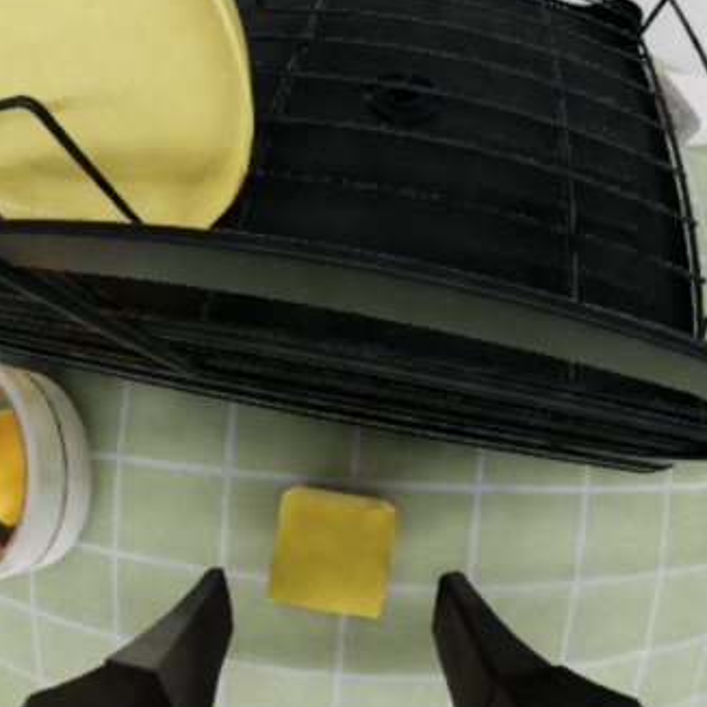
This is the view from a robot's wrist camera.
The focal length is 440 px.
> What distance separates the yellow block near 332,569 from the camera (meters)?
0.12
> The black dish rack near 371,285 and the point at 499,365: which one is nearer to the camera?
black dish rack near 371,285
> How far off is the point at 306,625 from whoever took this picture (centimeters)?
14
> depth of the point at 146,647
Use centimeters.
7
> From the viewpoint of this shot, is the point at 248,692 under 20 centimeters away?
Yep.
